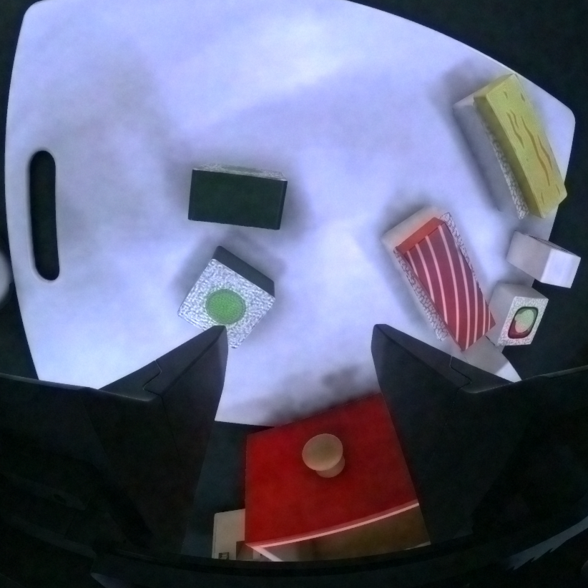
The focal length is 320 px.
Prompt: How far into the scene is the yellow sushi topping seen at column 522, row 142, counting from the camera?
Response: roughly 0.119 m

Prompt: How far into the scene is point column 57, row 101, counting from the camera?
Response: roughly 0.119 m

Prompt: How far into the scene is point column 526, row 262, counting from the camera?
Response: roughly 0.161 m

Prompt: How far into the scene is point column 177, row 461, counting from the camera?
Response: roughly 0.063 m

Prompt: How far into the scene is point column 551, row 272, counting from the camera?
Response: roughly 0.146 m

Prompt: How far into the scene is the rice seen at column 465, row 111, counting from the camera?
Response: roughly 0.130 m

